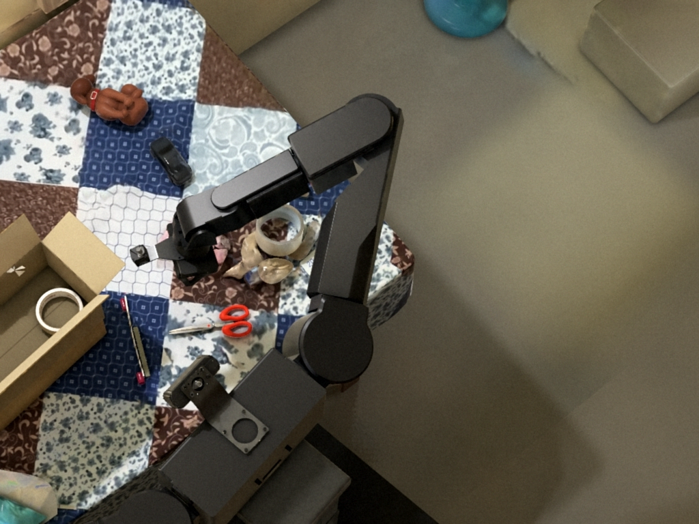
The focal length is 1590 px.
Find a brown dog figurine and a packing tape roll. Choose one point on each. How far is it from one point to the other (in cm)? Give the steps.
Brown dog figurine: at (131, 104), depth ≈ 297.8 cm
Packing tape roll: at (295, 244), depth ≈ 289.6 cm
Offset in the image plane ≈ 40.7 cm
Depth offset = 297.8 − 289.6 = 8.2 cm
Straight-line distance = √(offset in the image plane² + depth offset²) = √(40.7² + 8.2²) = 41.5 cm
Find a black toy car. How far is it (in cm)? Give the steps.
Pixel: (171, 160)
Opposite edges: (155, 139), (186, 182)
Span in pixels = √((186 − 155)² + (182 − 139)²) = 53 px
True span ≈ 10.5 cm
Depth = focal length × true span / span in pixels = 1590 × 10.5 / 53 = 315.0 cm
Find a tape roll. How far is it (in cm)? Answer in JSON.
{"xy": [76, 298], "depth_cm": 275.5}
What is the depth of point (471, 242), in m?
3.74
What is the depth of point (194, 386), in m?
2.36
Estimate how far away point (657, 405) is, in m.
3.60
